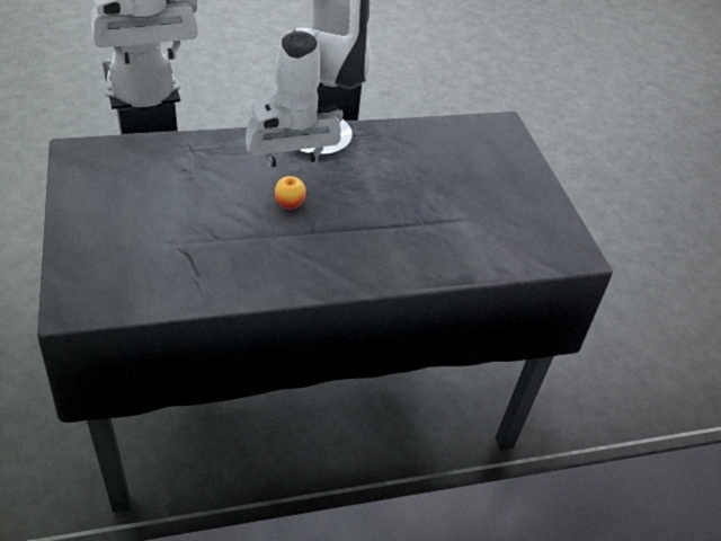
| the spot at pixel <401, 364> to the spot at pixel <238, 86> straight line (m) | 2.04 |
| the spot at pixel <439, 194> depth from viewpoint (m) | 1.86 |
| depth diff the spot at pixel <238, 86> - the spot at pixel <312, 449> (m) | 1.21 |
